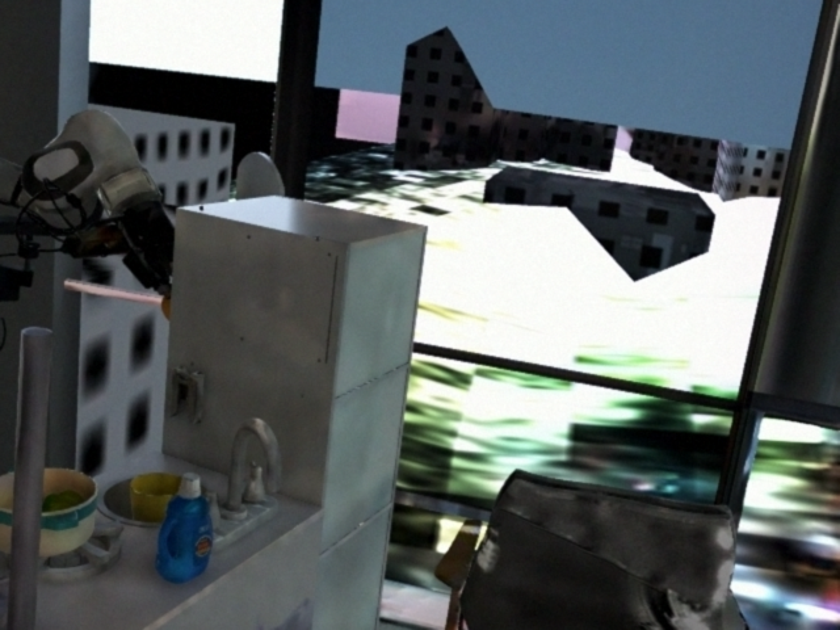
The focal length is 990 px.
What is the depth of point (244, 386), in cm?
141.6
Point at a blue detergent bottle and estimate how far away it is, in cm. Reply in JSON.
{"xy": [187, 563], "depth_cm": 114.6}
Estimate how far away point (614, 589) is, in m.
2.205
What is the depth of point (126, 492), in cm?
140.2
